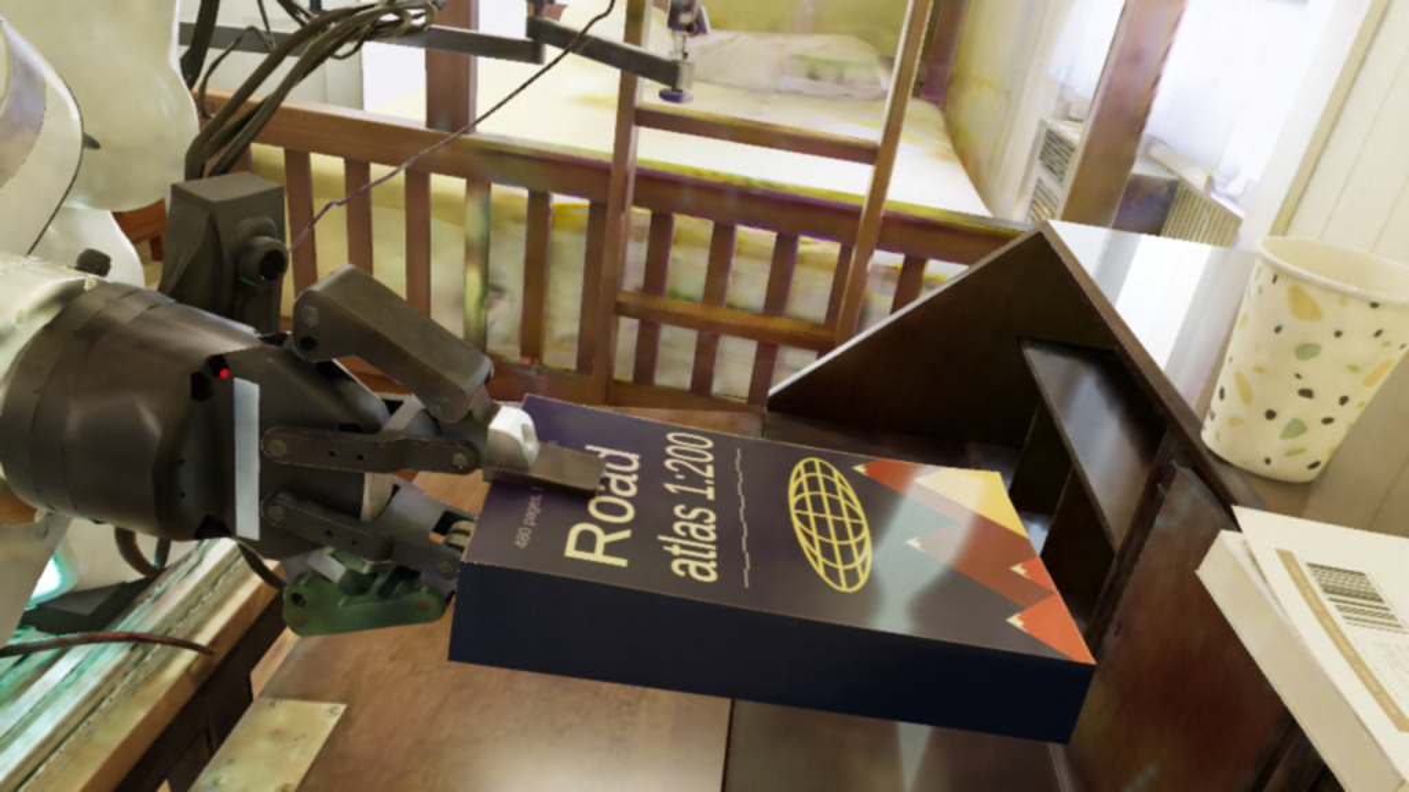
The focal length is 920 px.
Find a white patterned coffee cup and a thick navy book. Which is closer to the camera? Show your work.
White patterned coffee cup: at (1338, 325), depth ≈ 43.5 cm
Thick navy book: at (691, 579), depth ≈ 27.2 cm
Comparison: 27.2 < 43.5
Closer to the camera: thick navy book
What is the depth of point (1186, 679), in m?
0.512
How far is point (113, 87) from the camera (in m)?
0.492
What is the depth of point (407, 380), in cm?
28.0
